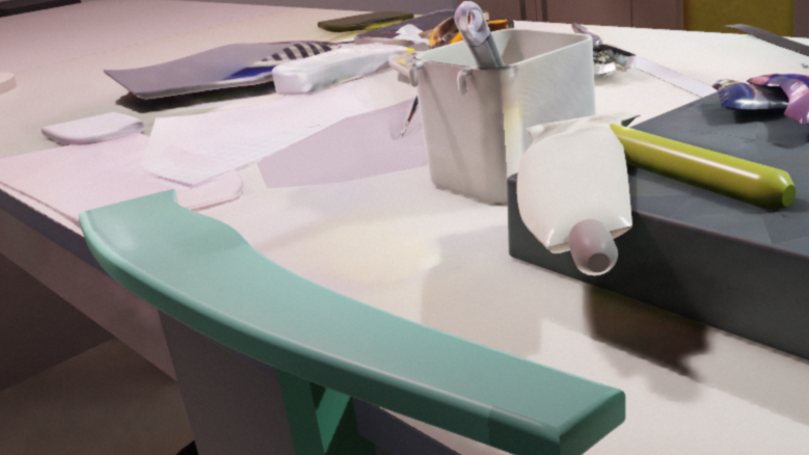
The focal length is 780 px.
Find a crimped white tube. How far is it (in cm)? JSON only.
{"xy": [584, 177], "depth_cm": 32.8}
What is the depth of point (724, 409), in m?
0.262
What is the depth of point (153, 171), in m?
0.551
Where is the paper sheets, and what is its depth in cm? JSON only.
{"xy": [259, 126], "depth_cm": 64.0}
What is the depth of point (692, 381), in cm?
27.8
